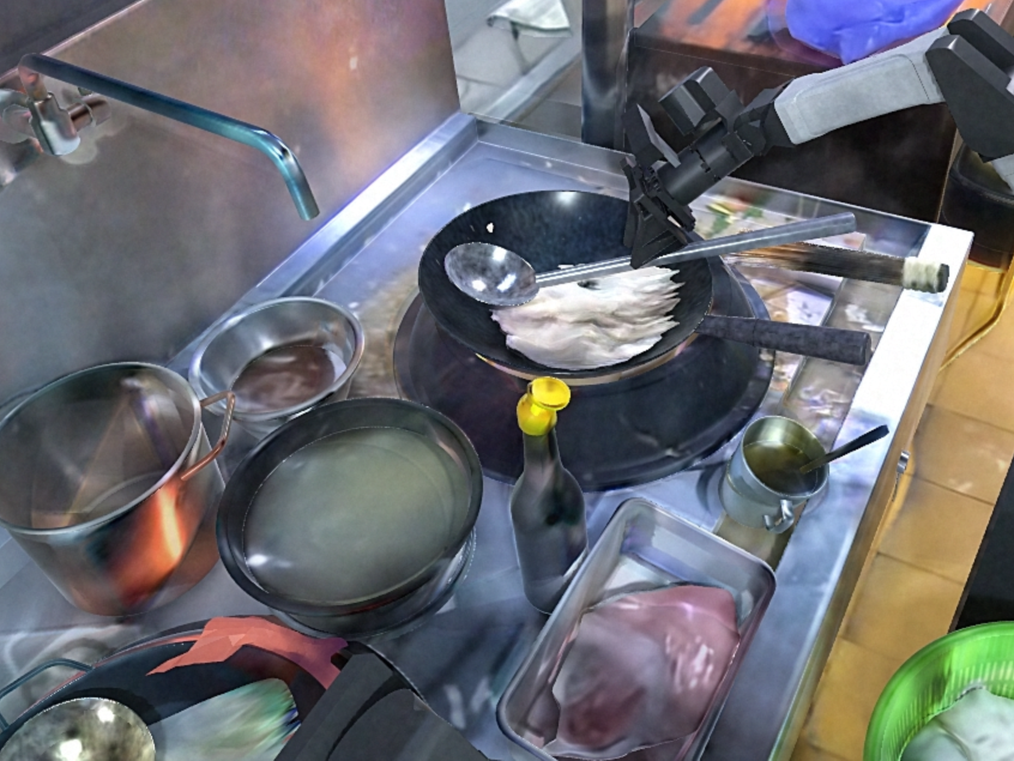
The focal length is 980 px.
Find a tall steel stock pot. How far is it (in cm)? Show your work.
Location: (79, 489)
Opposite edges: (64, 597), (87, 369)
Span in the image = √((87 − 64)² + (597 − 369)²) = 229 px
Physical span ≈ 24.4 cm
Distance from the camera = focal length × physical span / span in the image = 980 × 24.4 / 229 = 104.4 cm
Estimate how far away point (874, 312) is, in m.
1.34
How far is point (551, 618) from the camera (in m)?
0.90
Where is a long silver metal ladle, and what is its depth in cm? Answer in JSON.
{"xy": [505, 285], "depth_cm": 128.7}
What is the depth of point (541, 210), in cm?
137.5
